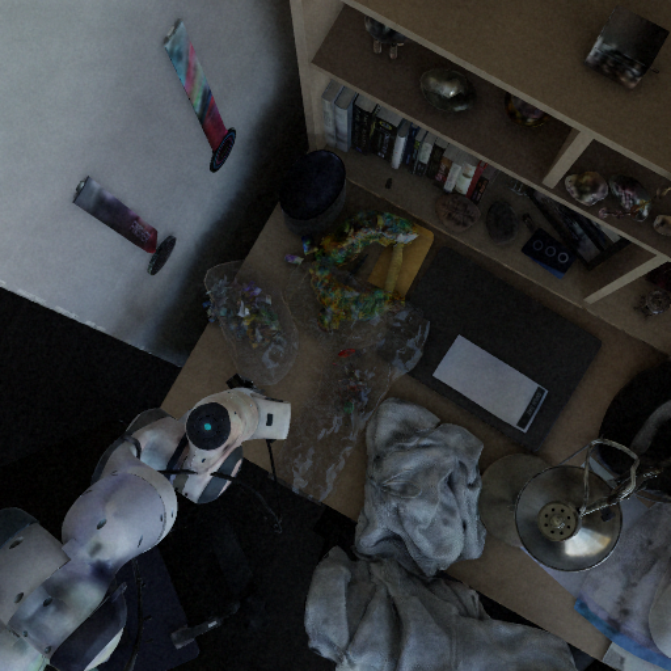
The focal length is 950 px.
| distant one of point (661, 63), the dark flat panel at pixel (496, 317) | the dark flat panel at pixel (496, 317) |
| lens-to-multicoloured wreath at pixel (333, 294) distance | 1.75 m |
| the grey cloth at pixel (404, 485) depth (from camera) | 1.70 m |
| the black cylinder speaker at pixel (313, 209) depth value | 1.70 m |
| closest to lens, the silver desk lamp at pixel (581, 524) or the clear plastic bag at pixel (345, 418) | the silver desk lamp |
